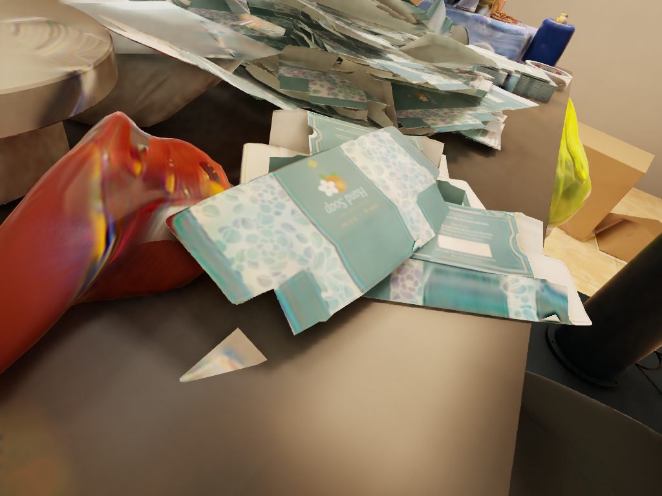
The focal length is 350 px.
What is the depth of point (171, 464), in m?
0.104
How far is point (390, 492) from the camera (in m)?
0.112
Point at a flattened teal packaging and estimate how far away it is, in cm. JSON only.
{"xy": [439, 272], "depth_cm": 17.9}
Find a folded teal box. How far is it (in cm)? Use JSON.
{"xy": [273, 237], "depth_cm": 14.3}
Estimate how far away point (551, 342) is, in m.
0.879
